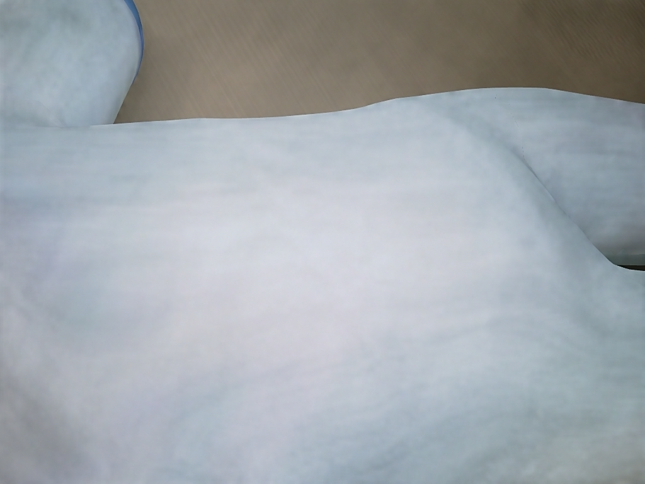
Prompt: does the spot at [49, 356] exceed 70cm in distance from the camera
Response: no

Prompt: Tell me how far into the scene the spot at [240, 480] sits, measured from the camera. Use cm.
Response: I'd estimate 40.4cm.

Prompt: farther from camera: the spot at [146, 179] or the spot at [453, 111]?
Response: The spot at [453, 111] is further away.

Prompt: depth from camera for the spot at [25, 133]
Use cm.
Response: 46.7cm from the camera.

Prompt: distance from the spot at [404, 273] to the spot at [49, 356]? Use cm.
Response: About 9.4cm apart.

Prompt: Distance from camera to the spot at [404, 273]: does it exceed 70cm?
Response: no

